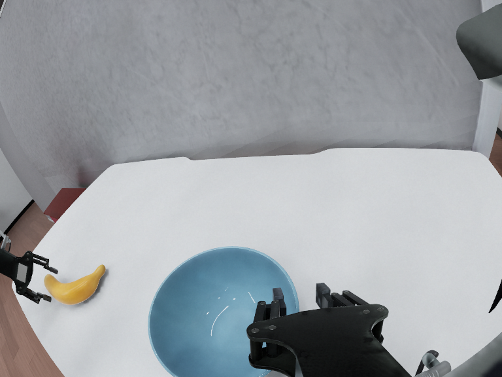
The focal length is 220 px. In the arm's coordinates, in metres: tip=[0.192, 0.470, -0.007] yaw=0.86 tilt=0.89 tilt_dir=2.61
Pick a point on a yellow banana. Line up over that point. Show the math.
Yellow banana: pixel (70, 292)
Going straight down, the gripper lands at: (303, 319)
Gap right in the image: about -0.370 m
Gap up in the image: about 0.035 m
Image right, in the arm's axes = (cos(yaw), sin(yaw)) = (cos(0.86), sin(0.86)) = (0.652, 0.758)
Image up, in the arm's axes = (-sin(yaw), cos(yaw)) = (-0.758, 0.652)
Move = gap right * image right + gap up * image up = -0.370 * (0.652, 0.758) + 0.035 * (-0.758, 0.652) = (-0.268, -0.258) m
Target = tip + move = (0.192, 0.470) + (-0.268, -0.258) = (-0.076, 0.212) m
Distance to move = sqrt((-0.268)^2 + (-0.258)^2) = 0.372 m
Lined up to begin with (within 0.02 m)? 0.372 >= 0.02, so no
